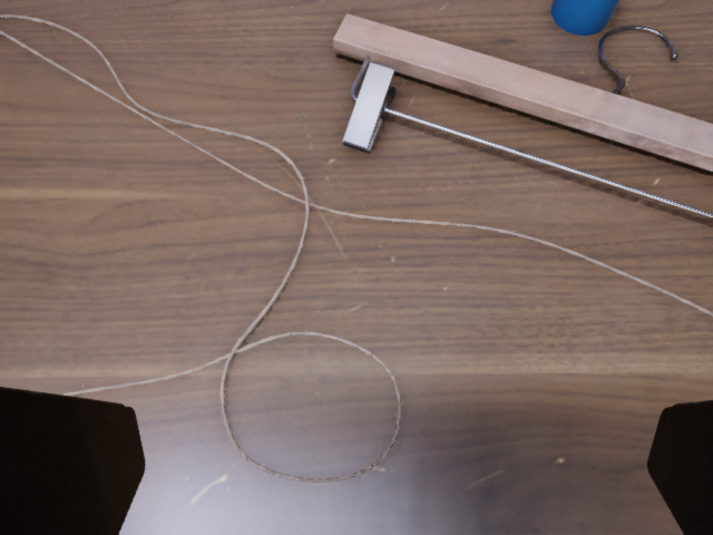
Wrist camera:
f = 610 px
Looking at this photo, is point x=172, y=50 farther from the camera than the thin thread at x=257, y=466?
Yes.
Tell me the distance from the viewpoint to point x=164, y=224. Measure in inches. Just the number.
14.0
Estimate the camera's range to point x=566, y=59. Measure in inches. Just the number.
15.8
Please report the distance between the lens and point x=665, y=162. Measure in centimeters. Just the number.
37.2
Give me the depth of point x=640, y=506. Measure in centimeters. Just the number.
29.8
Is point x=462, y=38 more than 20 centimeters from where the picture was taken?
Yes.
